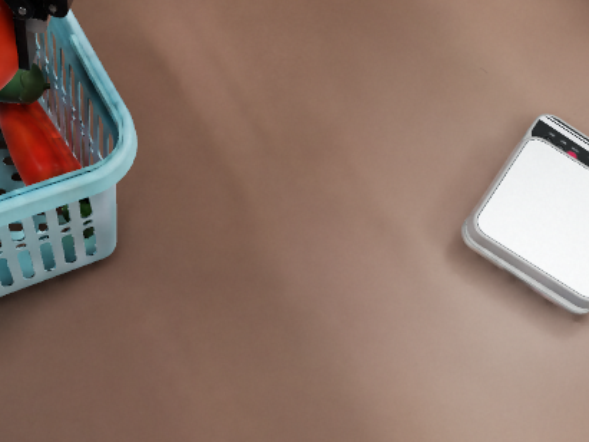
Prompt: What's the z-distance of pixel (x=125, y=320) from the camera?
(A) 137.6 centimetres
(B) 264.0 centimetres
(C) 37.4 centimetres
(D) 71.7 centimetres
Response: D

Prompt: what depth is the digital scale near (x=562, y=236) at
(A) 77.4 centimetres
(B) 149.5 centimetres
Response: A

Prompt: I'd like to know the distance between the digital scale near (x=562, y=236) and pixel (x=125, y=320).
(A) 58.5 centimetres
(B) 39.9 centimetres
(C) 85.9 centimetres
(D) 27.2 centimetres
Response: B

